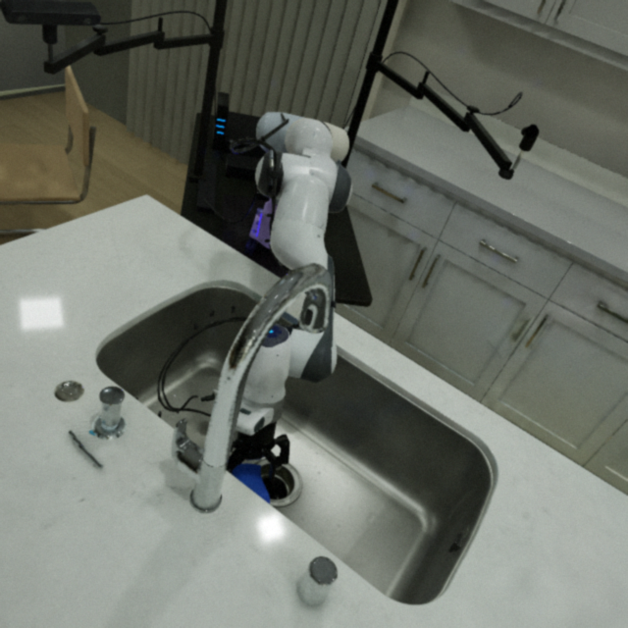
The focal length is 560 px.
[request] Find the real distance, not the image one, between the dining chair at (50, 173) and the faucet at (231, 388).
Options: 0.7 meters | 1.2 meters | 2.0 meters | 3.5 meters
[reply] 2.0 meters
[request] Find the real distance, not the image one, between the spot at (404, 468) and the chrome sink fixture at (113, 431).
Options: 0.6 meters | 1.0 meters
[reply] 0.6 meters
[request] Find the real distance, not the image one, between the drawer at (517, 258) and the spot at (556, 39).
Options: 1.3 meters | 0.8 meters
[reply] 0.8 meters
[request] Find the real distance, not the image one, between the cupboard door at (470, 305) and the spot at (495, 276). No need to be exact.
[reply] 0.2 meters
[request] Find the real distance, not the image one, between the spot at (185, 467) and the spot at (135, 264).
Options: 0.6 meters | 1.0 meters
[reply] 0.6 meters
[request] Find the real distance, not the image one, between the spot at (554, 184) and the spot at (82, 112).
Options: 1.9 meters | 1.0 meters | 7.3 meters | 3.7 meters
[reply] 1.9 meters
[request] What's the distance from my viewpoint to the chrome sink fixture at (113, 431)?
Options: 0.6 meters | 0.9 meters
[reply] 0.9 meters
